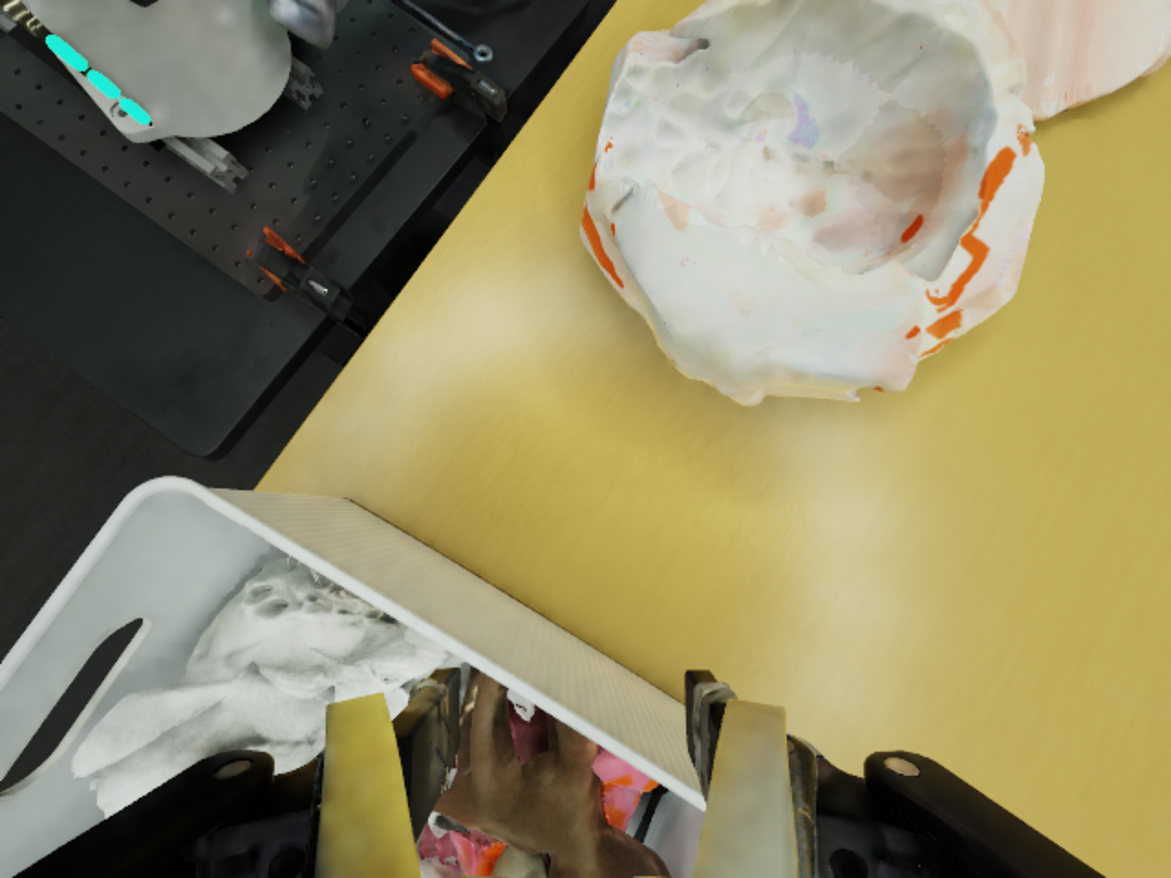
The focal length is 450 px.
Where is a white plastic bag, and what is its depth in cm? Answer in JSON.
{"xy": [745, 264], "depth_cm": 26.1}
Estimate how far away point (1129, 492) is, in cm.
38.7
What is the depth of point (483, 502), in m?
0.365
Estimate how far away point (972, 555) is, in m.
0.375
